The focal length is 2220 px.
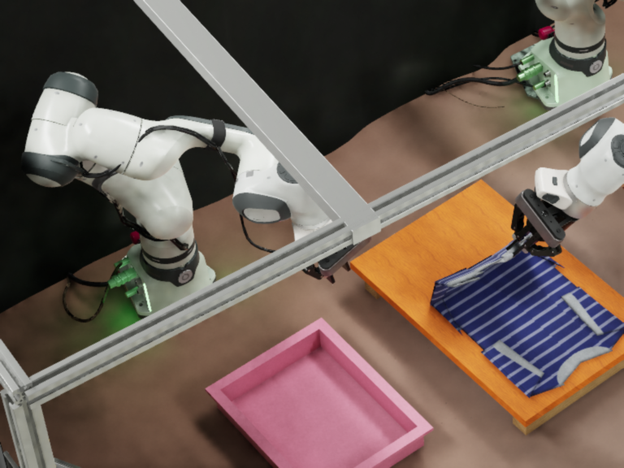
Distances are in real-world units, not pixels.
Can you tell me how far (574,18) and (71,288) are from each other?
4.001 feet

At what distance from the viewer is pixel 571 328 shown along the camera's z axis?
4.459 m

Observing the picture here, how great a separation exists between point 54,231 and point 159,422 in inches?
19.08

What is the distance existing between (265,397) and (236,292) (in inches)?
55.80

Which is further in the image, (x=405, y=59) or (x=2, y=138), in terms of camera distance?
(x=405, y=59)

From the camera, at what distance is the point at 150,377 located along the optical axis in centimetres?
455.5

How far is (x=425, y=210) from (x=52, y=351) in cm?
86.2

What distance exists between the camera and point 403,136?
4.975 metres

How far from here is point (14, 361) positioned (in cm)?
302.3

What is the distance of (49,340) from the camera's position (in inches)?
182.63

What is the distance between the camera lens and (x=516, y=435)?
4.397 m

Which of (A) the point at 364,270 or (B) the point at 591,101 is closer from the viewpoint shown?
(B) the point at 591,101

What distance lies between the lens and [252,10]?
459.8cm

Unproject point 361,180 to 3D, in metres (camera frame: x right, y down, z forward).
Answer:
(0.108, -0.117, 4.888)

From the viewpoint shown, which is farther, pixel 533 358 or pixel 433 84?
pixel 433 84

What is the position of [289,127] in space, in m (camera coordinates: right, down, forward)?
(-0.033, -0.158, 3.302)

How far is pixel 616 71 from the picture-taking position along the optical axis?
5073 millimetres
